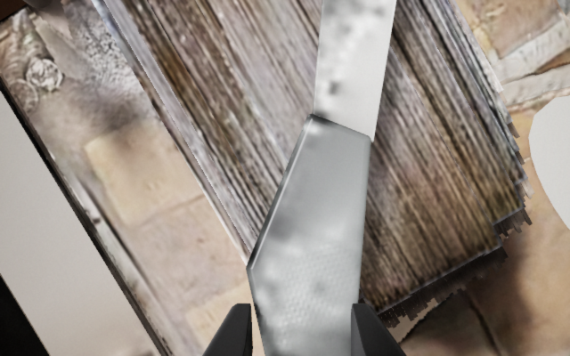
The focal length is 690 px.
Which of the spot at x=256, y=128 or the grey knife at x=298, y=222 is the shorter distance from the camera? grey knife at x=298, y=222
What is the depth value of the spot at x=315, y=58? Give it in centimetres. 17
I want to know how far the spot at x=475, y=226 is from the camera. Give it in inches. 7
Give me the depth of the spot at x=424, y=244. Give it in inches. 7
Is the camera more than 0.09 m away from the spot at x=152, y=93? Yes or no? Yes
